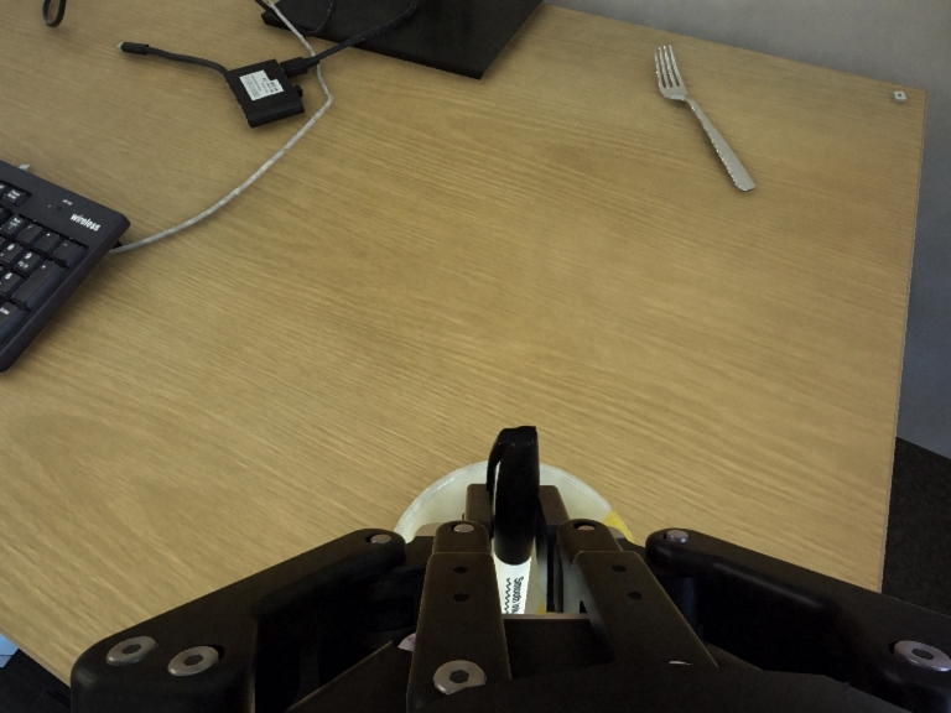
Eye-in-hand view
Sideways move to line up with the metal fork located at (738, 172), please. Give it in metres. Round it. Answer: 0.22 m to the right
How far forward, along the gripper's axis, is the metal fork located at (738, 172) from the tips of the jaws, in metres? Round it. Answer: approx. 0.30 m
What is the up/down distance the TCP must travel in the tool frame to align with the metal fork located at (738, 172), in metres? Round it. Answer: 0.20 m up
